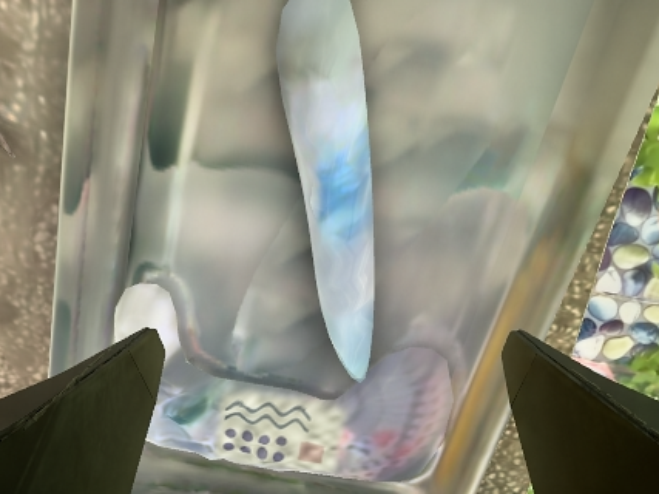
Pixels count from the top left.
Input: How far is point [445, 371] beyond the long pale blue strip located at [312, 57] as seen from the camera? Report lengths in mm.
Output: 57 millimetres
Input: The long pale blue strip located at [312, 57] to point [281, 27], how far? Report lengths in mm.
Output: 17 millimetres
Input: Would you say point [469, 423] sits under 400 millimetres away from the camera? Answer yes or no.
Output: Yes
